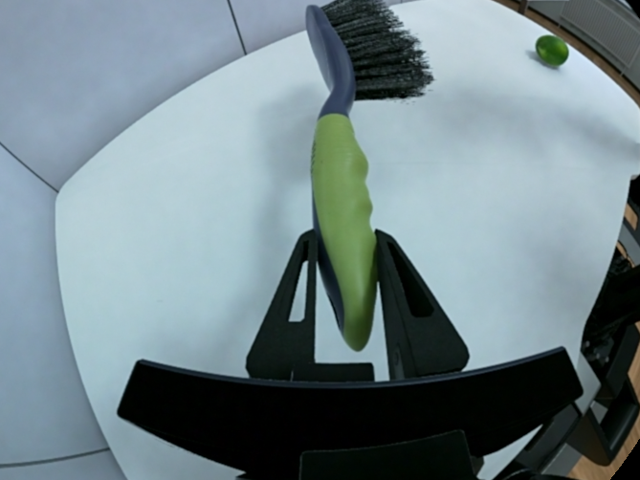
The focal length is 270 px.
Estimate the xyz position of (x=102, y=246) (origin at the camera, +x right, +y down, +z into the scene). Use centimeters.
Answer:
(-24.7, 1.0, 24.2)

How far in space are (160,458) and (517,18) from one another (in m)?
1.074

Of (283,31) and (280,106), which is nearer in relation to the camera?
(280,106)

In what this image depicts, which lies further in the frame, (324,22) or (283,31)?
(283,31)

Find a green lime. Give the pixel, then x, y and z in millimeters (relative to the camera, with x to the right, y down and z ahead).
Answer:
(551,44), at (443, -354, 282)

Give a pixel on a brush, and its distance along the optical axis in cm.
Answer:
(342,225), 11.3 cm

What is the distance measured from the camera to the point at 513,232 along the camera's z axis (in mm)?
212

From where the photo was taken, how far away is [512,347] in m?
0.174

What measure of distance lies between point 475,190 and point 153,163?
36.1cm

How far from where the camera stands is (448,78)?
30.2 centimetres

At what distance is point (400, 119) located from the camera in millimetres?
273

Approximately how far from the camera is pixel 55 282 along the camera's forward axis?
0.743 feet

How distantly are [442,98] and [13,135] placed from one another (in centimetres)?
59.0

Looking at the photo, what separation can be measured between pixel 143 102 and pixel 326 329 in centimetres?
40.5

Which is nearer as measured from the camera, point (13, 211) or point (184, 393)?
point (184, 393)

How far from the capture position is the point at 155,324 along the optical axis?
0.672 feet

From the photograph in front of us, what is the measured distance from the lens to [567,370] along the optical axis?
41mm

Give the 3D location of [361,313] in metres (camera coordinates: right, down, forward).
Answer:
(0.016, 0.028, 0.101)

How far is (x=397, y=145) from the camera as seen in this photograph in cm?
25.8
